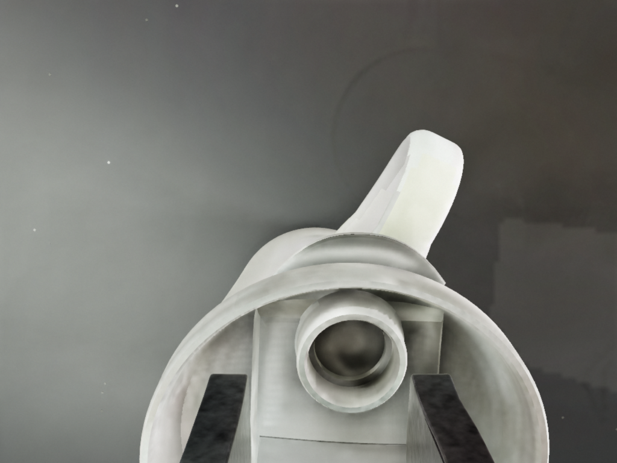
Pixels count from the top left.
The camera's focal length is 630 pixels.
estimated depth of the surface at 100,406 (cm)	28.1
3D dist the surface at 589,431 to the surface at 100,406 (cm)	21.9
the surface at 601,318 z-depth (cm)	27.8
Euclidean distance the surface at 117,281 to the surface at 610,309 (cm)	21.4
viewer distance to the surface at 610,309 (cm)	27.8
